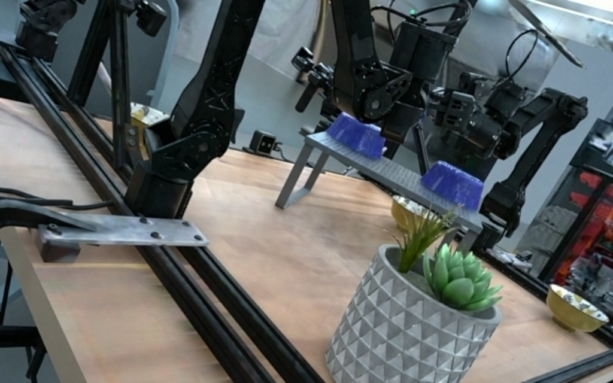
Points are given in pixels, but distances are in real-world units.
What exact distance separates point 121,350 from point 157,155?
0.218 m

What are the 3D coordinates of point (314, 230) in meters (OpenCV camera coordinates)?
(0.014, 0.065, 0.893)

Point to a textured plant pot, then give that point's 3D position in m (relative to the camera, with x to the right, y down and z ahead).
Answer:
(445, 321), at (0.119, 0.111, 0.453)

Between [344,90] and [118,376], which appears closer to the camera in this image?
[118,376]

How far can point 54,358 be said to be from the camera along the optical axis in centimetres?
41.6

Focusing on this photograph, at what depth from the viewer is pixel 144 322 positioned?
1.524ft

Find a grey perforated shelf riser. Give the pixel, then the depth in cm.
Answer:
[328, 143], 90.4 cm

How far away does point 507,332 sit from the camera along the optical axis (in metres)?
0.862

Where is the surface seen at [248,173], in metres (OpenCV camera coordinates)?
(-0.112, -0.035, 1.025)

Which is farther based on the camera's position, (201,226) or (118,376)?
(201,226)

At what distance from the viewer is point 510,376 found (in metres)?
0.707

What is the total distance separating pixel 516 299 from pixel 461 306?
2.187 ft

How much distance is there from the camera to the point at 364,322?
491mm

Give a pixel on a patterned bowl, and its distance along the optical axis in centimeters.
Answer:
(572, 313), 99.2 centimeters

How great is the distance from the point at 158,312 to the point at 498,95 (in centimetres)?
77.7

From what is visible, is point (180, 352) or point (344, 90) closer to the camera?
point (180, 352)

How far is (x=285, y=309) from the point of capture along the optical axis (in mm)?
596

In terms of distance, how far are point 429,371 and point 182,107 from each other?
38.0 centimetres

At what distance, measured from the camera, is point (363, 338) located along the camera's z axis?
490mm

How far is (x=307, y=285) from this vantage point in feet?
2.232
